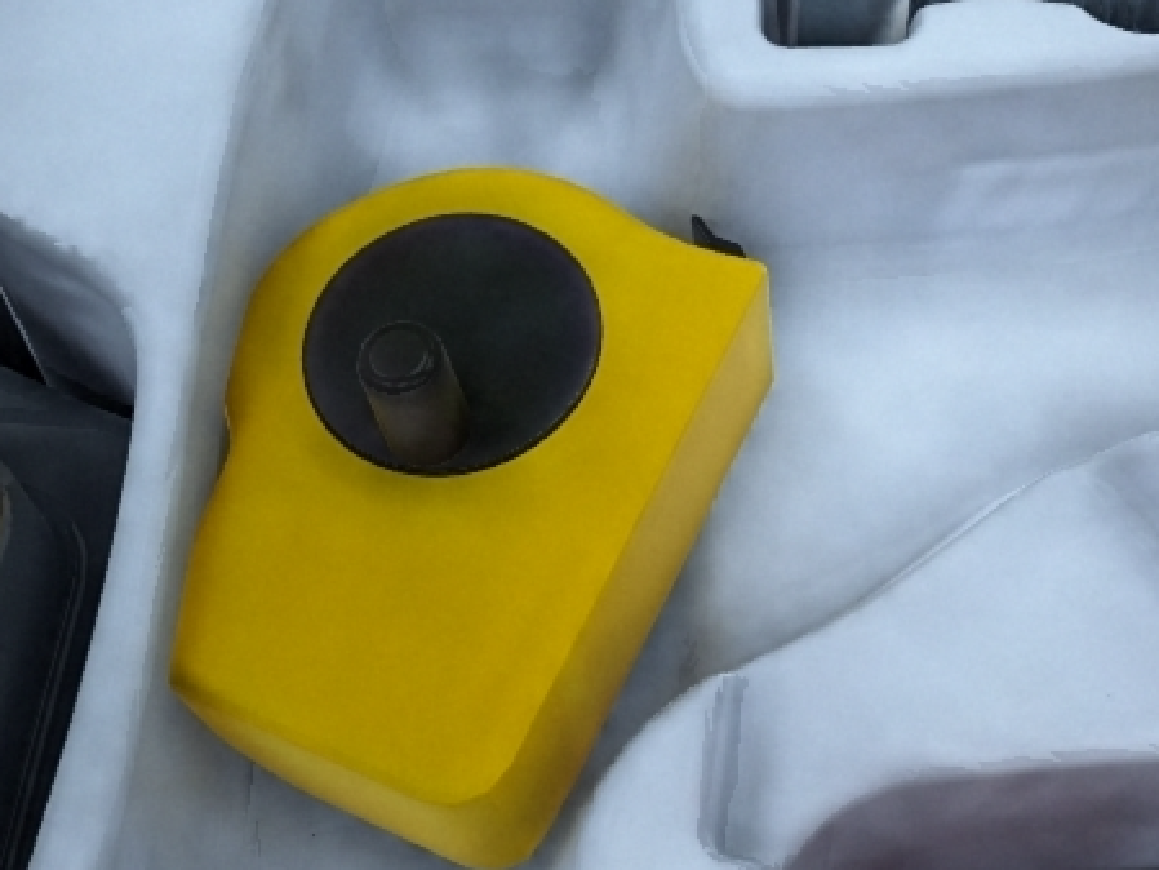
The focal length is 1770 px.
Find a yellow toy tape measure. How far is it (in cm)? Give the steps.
Location: (385, 618)
Endpoints: (292, 784), (586, 188)
Size in the image = sqrt((586 - 292)**2 + (784 - 188)**2) = 665 px
Real size ~ 6.6 cm
Depth = focal length * real size / size in the image = 1770 * 6.6 / 665 = 17.6 cm
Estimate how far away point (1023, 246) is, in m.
0.201
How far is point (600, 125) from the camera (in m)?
0.218
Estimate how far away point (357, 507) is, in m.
0.169
